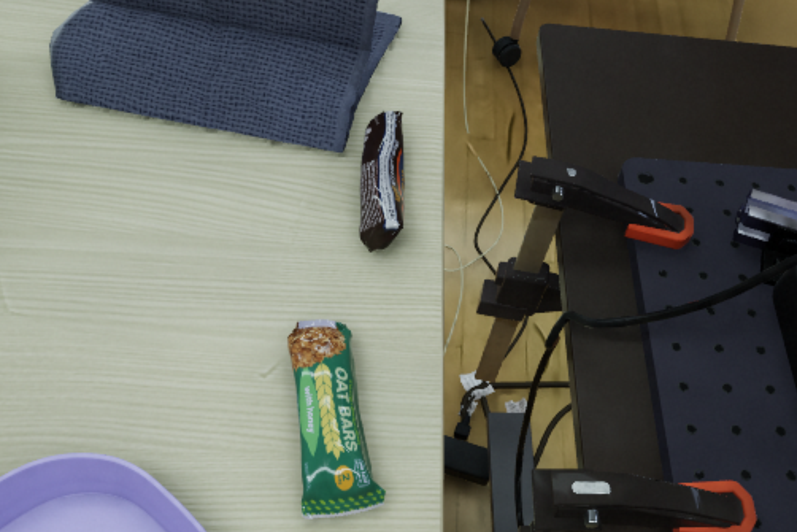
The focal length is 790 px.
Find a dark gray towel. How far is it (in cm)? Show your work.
Pixel: (318, 7)
Edge pixels: (49, 49), (387, 49)
Size in the image = 387 - 49 = 338 px
True size ≈ 26.4 cm
Distance from the camera = focal length · true size / size in the image = 790 · 26.4 / 338 = 61.7 cm
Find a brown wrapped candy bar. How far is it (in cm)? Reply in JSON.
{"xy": [389, 159], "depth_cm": 59.9}
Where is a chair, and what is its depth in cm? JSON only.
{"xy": [507, 54], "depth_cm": 172.3}
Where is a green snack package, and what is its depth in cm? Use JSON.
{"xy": [351, 486], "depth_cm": 46.7}
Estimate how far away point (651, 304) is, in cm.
46.3
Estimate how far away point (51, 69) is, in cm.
61.1
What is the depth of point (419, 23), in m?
0.717
